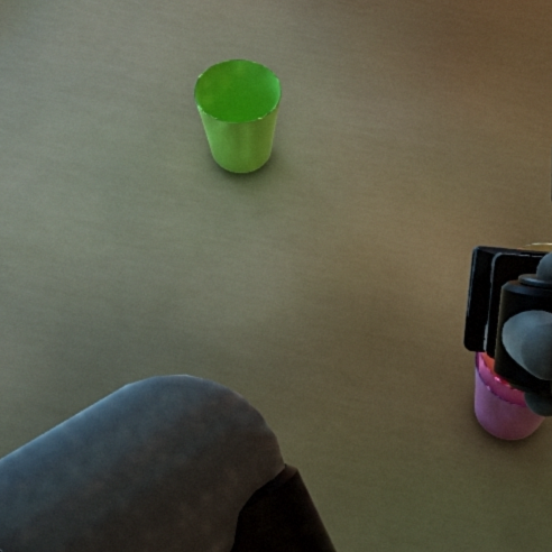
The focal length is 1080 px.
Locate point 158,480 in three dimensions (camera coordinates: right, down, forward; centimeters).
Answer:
(-3.7, 6.5, 34.5)

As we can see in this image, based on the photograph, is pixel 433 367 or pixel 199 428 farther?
pixel 433 367

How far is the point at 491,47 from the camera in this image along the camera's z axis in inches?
44.05

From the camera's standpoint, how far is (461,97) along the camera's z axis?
1.080 m

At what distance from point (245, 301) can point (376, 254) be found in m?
0.127

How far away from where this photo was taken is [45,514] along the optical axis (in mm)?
314

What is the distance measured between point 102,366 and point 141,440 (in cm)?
56.7

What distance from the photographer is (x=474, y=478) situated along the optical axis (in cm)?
85.1

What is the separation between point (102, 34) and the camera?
1.132 metres

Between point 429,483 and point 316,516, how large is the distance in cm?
47.1

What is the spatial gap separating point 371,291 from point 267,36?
0.329m

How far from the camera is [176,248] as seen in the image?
98.0 cm

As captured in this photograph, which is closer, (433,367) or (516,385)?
(516,385)

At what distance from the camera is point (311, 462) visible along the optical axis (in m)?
0.861

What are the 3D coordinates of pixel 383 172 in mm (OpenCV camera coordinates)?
(102, -99, 1027)

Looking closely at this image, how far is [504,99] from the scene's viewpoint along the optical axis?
1078mm

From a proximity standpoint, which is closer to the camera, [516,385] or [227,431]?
[227,431]

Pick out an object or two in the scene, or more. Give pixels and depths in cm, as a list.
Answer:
- green plastic cup [240, 111]: 103.4 cm
